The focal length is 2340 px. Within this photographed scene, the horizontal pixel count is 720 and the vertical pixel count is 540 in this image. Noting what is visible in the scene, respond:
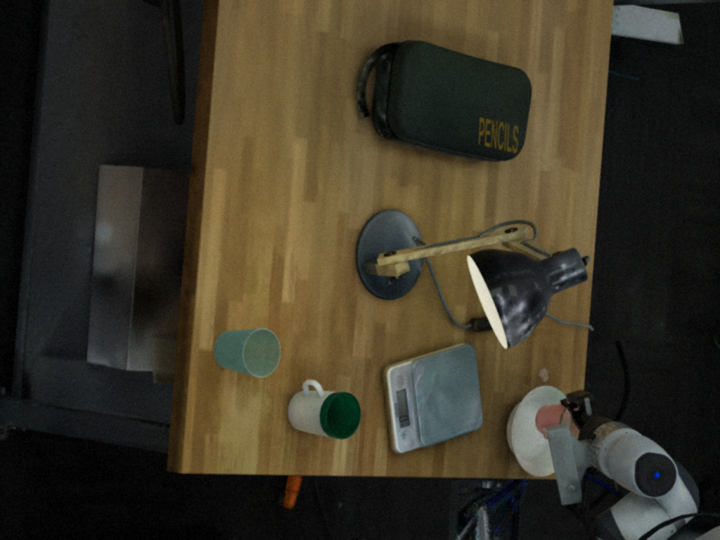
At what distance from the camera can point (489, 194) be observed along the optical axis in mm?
4032

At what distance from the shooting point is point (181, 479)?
177.82 inches

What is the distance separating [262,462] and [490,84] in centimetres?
74.8

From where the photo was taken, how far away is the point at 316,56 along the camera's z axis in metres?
3.753

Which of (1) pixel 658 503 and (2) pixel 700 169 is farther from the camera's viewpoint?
(2) pixel 700 169

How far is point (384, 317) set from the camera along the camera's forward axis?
3.877 meters

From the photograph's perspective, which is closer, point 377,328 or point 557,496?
point 377,328

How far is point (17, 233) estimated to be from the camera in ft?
13.914

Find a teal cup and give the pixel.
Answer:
[256, 358]

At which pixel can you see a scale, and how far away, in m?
[444,389], 3.938 m

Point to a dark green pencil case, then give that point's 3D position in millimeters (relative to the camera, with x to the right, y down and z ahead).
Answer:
(494, 113), at (226, -263, 3924)

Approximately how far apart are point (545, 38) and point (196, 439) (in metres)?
1.014

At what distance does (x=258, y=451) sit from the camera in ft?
12.151

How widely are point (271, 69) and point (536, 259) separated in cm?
51.7

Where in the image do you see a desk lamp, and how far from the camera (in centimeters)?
(508, 302), 338.9 centimeters

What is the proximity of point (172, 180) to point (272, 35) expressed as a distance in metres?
0.569

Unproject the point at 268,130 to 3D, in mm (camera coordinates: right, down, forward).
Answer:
(-145, -221, 3692)

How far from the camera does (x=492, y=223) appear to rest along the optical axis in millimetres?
4039

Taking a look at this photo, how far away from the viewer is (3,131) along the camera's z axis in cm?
421.2

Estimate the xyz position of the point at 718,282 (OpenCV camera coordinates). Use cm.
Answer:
(85.9, 2.9, 559.1)

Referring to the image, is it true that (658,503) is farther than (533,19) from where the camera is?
No
